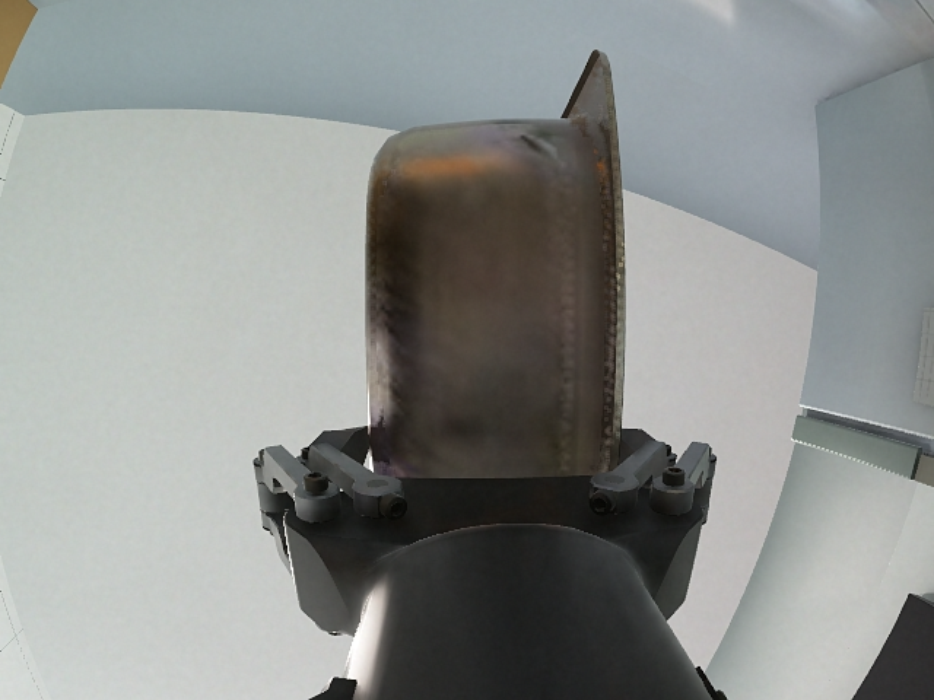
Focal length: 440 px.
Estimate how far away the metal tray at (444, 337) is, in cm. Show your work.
Physical size ≈ 9.6 cm
Edges: (364, 263), (626, 263)
Size in the image = 626 − 364 = 262 px
Depth = focal length × physical size ÷ size in the image = 440 × 9.6 ÷ 262 = 16.1 cm
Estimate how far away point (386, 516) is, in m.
0.085
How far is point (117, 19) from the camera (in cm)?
64.6
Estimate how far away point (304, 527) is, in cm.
8.0
